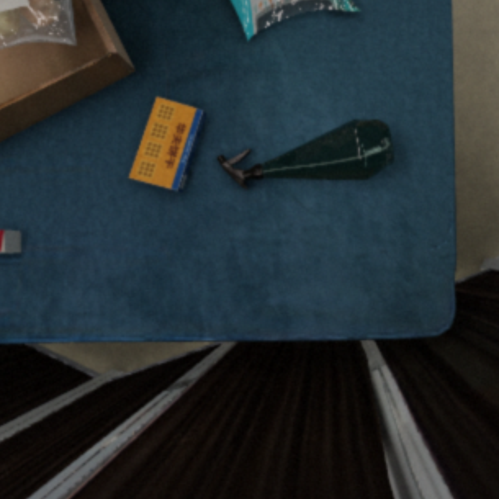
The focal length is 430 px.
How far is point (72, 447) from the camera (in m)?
0.673
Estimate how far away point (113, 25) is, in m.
0.850
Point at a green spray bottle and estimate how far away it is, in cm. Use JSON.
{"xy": [373, 149], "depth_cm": 71.7}
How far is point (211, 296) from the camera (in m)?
0.811
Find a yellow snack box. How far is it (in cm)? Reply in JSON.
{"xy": [159, 149], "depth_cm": 80.6}
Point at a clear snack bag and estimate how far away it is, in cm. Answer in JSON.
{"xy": [10, 4], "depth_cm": 64.7}
